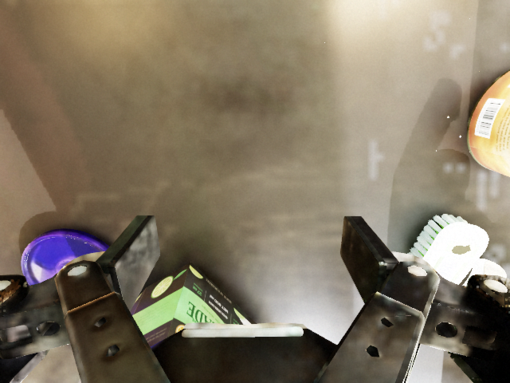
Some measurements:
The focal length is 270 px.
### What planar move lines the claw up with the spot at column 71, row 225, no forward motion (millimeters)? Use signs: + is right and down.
-162, 52

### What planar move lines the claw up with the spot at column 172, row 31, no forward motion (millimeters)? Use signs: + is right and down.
-54, -99

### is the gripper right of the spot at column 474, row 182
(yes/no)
no

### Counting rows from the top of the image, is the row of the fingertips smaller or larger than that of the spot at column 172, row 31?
larger

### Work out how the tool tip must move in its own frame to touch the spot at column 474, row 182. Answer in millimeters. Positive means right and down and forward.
189, 12, 95

